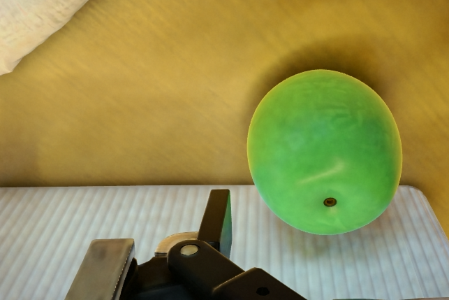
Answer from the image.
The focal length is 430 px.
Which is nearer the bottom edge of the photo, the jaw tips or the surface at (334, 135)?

The jaw tips.

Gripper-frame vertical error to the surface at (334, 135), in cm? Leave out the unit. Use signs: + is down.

-2.1

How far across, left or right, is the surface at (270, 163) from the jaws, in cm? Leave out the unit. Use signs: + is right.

-2.8

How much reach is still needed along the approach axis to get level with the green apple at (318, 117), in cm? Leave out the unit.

2.2

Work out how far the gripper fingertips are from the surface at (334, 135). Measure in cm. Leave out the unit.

2.6

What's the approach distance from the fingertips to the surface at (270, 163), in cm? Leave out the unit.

2.3

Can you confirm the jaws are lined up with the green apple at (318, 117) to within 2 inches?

Yes.

